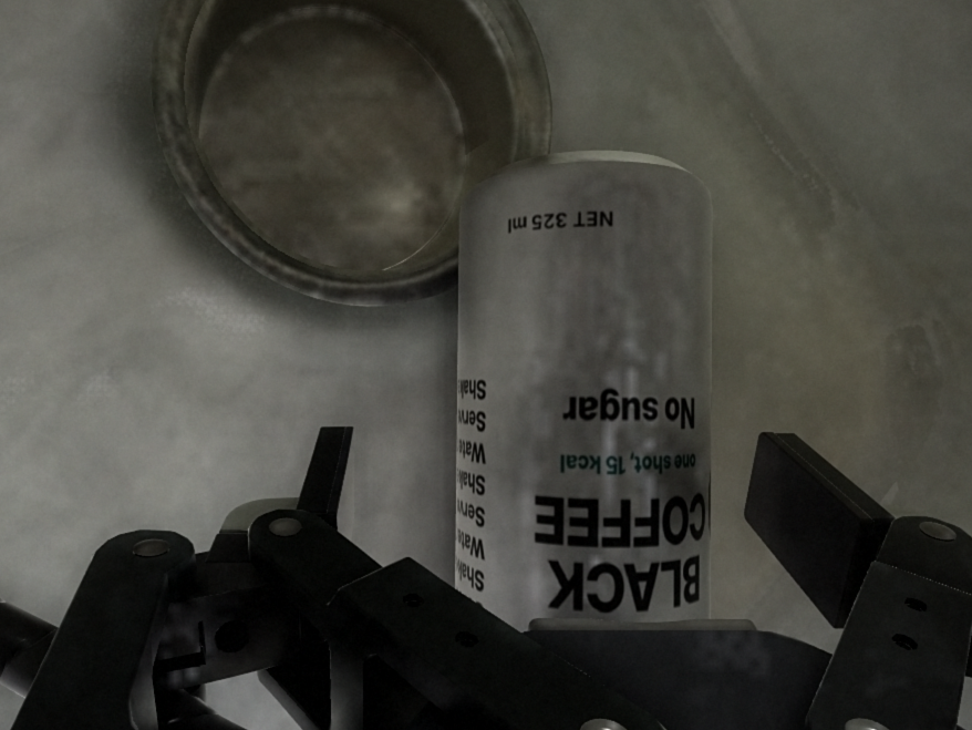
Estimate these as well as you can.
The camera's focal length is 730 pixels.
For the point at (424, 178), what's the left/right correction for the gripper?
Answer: 2.4 cm left
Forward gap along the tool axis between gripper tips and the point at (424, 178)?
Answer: 8.6 cm
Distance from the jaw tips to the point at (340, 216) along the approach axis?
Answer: 7.5 cm
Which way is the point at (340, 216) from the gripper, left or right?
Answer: left
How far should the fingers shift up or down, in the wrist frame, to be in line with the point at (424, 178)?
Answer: 5.4 cm up
